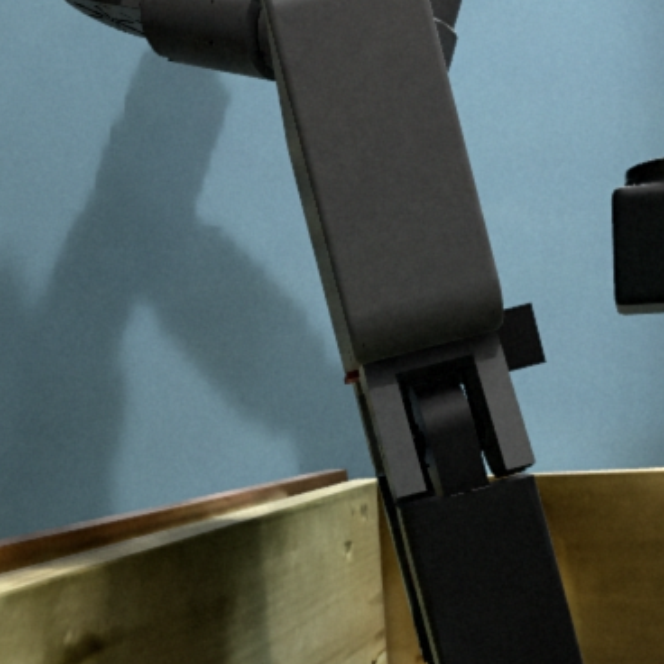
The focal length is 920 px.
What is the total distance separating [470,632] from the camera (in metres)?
0.256

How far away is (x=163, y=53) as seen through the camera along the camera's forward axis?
0.755 m

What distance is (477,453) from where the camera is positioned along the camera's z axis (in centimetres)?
26.5

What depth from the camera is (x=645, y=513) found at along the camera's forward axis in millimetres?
563

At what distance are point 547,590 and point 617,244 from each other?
0.410 feet

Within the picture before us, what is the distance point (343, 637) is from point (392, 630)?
95 millimetres

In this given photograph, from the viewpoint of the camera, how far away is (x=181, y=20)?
2.336ft

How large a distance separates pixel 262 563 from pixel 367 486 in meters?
0.186

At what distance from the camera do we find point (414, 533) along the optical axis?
0.855 ft

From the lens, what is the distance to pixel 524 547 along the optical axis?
0.259 metres

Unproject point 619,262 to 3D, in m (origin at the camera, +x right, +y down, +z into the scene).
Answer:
(0.098, -0.023, 0.316)

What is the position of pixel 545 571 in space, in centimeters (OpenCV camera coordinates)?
(6.2, 6.9, 25.8)

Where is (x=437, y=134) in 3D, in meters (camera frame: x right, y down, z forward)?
(0.029, -0.054, 0.262)

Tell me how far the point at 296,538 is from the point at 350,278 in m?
0.245

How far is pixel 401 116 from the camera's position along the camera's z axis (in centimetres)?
26.3

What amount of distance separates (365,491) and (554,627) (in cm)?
34.3

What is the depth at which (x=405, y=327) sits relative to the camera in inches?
10.23
